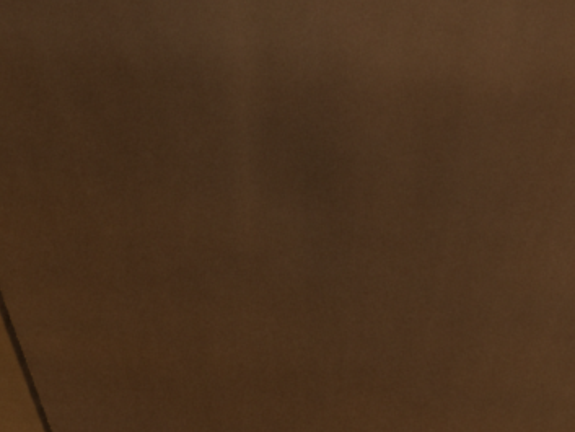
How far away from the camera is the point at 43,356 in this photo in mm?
632

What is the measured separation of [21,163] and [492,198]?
0.739 ft

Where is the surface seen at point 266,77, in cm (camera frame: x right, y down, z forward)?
(-0.9, -5.9, 44.5)

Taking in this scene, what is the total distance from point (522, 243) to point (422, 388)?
0.15m

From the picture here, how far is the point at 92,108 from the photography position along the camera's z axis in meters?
0.47

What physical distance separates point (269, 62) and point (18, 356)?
29.3 centimetres

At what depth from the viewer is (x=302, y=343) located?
1.951ft

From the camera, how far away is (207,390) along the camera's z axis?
0.64 metres

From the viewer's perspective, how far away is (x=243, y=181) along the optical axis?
1.629ft

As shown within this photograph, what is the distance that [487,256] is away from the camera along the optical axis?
52.0cm

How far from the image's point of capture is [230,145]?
0.48 meters

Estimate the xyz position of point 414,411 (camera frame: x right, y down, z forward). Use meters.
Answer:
(0.079, 0.122, 0.640)

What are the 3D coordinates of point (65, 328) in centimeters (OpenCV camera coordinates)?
(-12.8, 6.5, 60.7)

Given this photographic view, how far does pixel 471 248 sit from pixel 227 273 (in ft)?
0.43

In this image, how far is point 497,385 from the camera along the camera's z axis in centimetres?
60.8

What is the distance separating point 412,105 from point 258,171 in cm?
8.5

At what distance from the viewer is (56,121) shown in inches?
18.87

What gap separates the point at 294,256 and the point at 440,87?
138mm
